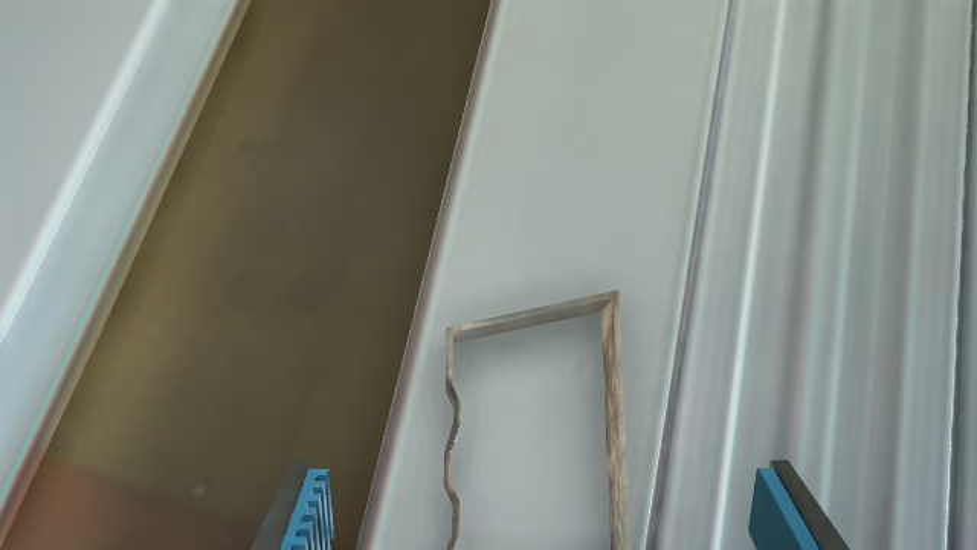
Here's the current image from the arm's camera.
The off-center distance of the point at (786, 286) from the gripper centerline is 7 centimetres to the right.
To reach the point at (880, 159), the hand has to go right.
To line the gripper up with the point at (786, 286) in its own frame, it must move 2 centimetres up.
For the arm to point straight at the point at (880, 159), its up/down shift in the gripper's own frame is 5 centimetres up.
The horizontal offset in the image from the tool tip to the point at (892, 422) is 9 centimetres to the right.
